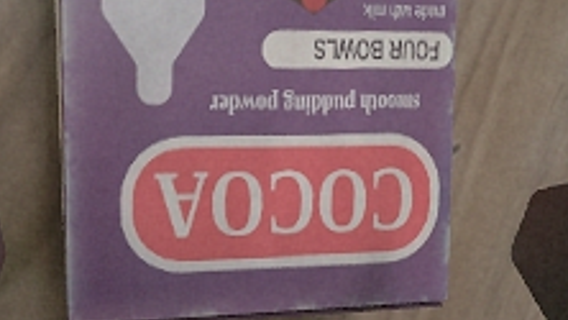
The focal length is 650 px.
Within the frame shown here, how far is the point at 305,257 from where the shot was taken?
0.122m

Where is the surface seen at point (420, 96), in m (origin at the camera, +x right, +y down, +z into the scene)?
(0.025, -0.012, 0.127)

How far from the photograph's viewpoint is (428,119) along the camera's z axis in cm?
12.8

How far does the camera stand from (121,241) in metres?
0.109

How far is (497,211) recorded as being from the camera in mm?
184

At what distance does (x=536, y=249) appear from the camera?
0.291 ft

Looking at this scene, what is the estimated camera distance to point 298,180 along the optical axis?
0.119 m

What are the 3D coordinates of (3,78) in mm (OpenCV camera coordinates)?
(-58, -17, 128)

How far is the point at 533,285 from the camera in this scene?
89 millimetres

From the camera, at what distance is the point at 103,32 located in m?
0.104

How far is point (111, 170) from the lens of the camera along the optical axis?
10.7 cm

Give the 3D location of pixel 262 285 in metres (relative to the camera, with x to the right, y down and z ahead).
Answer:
(-0.004, 0.023, 0.119)
